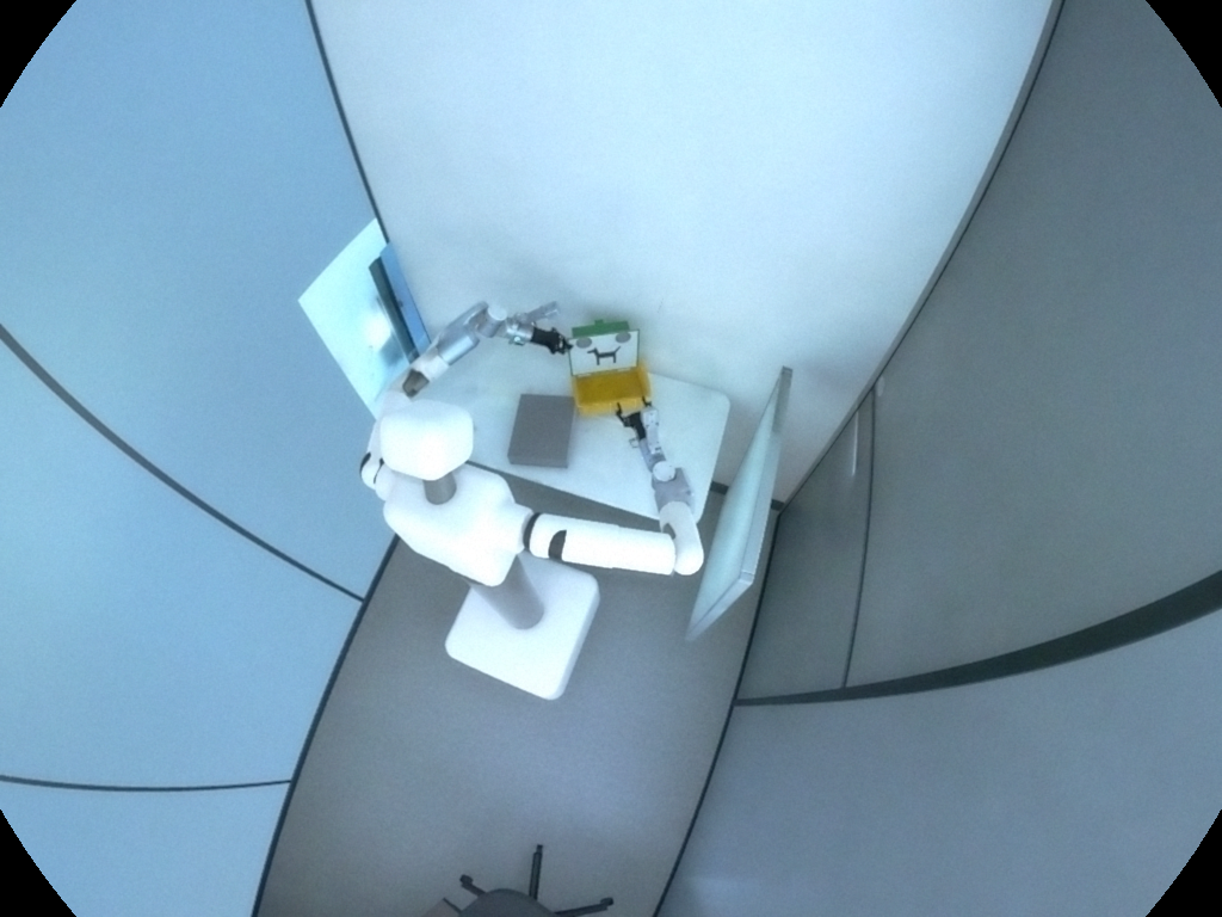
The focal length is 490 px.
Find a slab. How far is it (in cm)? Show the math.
Pixel: (536, 413)
Edge pixels: (513, 426), (572, 435)
Apparent size = √((572 − 513)² + (435 − 426)²) = 60 px
Physical size ≈ 20.0 cm
Distance from the camera = focal length × physical size / apparent size = 490 × 20.0 / 60 = 163.3 cm
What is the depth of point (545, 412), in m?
1.588
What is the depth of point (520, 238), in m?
1.373
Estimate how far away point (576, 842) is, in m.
1.549
